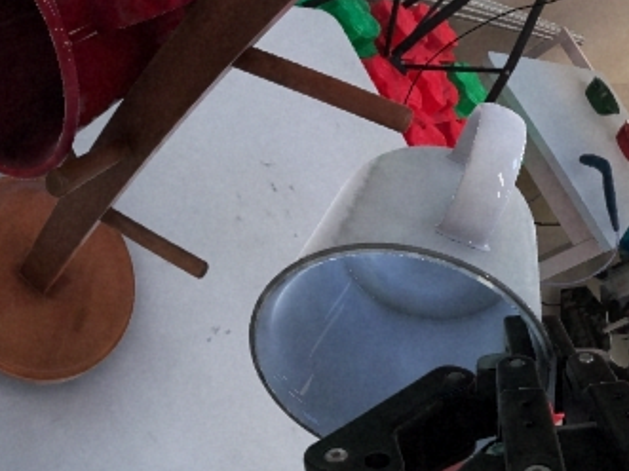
Can you tell how far the brown wooden mug stand at 38,266 is from the camera?
A. 20.5 cm B. 13.1 cm C. 8.4 cm D. 32.1 cm

D.

I'm trying to figure out if the spot at 21,441 or the spot at 574,194 is closer to the camera. Which?
A. the spot at 574,194 B. the spot at 21,441

B.

Is distance camera to the spot at 23,240 smaller than 22 cm?
A. No B. Yes

A.

What's the range from the camera to the spot at 219,188?
A. 32.8 cm B. 51.5 cm

B.

Looking at this photo, is the spot at 162,97 or the spot at 588,437 farther from where the picture was taken?
A. the spot at 588,437 B. the spot at 162,97

B.

What's the distance to the spot at 75,90 from the camera position?
A. 69.3 cm B. 143.9 cm C. 16.0 cm D. 33.3 cm

C.

